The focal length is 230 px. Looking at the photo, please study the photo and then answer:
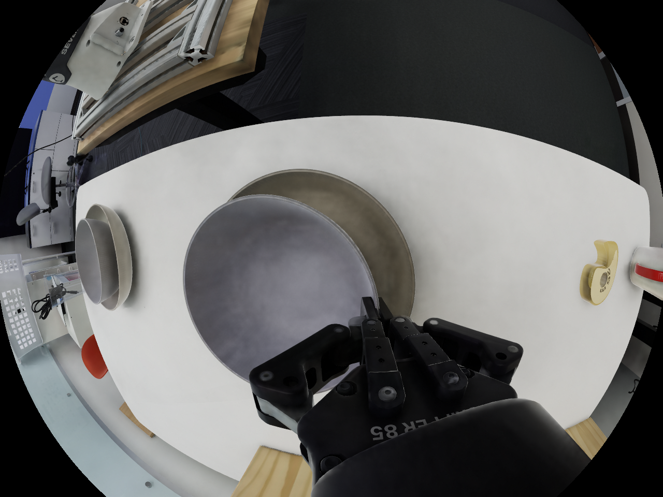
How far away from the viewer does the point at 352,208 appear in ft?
0.743

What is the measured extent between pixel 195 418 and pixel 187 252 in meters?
0.485

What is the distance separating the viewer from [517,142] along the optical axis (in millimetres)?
187

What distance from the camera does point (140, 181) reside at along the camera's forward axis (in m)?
0.296

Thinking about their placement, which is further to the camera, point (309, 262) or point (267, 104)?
point (267, 104)

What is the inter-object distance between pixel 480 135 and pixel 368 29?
1149 millimetres

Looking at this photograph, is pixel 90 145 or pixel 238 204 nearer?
pixel 238 204

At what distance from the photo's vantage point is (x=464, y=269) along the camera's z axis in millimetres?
223

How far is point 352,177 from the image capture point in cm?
23.3

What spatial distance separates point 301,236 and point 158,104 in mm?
349

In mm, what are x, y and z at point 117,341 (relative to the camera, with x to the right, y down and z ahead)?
(-585, 254, 401)

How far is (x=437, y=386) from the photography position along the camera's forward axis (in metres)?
0.066

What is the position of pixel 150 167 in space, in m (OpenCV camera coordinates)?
(-0.303, -0.135, 0.287)

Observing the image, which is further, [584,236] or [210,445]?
[210,445]

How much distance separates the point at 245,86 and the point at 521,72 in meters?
1.478

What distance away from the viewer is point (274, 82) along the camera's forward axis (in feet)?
3.019

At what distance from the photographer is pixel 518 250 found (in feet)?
0.677
